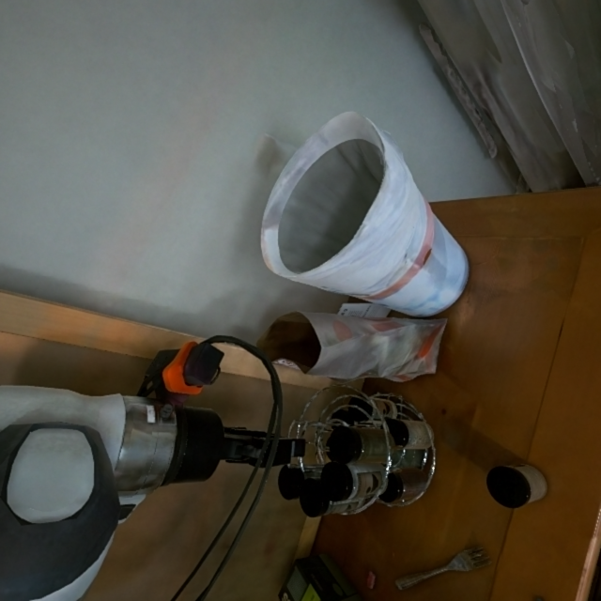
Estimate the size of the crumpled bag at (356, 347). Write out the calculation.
Real size ≈ 32.3 cm
Edge pixels: (256, 343), (438, 352)
Size in pixels = sqrt((438 - 256)^2 + (352 - 343)^2) = 182 px
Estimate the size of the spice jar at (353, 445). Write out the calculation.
Real size ≈ 7.9 cm
Edge pixels: (328, 445), (386, 445)
Size in pixels = 386 - 328 = 58 px
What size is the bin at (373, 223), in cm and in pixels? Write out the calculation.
Real size ≈ 29.4 cm
Edge pixels: (276, 182), (449, 233)
Size in pixels = sqrt((449 - 276)^2 + (233 - 182)^2) = 180 px
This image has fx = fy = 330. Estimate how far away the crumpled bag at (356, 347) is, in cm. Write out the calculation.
Distance = focal length * real size / size in pixels = 330 * 32.3 / 182 = 58.6 cm
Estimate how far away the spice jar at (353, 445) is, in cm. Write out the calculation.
Distance = focal length * real size / size in pixels = 330 * 7.9 / 58 = 44.9 cm
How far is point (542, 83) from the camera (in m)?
0.768
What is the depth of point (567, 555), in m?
0.408
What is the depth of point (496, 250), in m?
0.574
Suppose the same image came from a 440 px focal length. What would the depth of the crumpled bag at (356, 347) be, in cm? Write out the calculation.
Distance = focal length * real size / size in pixels = 440 * 32.3 / 182 = 78.1 cm
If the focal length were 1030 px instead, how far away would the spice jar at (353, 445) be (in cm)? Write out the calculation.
Distance = focal length * real size / size in pixels = 1030 * 7.9 / 58 = 140.3 cm
